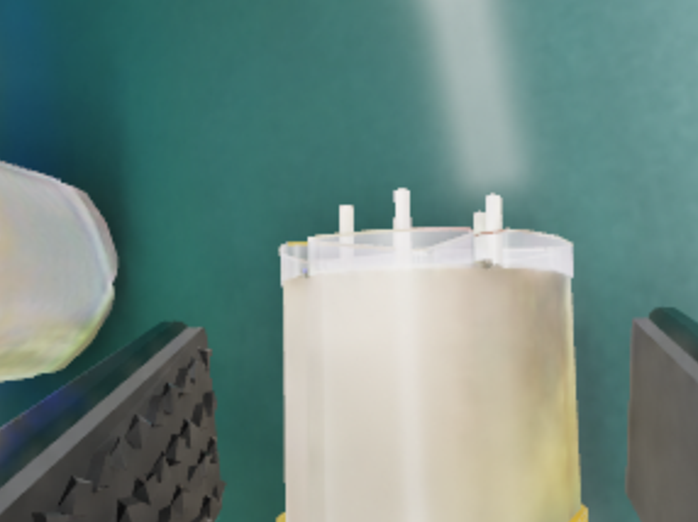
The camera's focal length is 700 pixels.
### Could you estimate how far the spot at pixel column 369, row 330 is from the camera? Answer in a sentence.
Along the camera's viewing axis, the spot at pixel column 369, row 330 is 78mm out.

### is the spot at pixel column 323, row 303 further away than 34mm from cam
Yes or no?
yes

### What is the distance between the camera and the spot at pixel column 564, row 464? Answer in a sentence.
The distance between the lens and the spot at pixel column 564, row 464 is 81mm.

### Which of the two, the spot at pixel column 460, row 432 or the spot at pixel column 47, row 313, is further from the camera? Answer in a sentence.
As for the spot at pixel column 460, row 432 and the spot at pixel column 47, row 313, the farther away is the spot at pixel column 47, row 313.

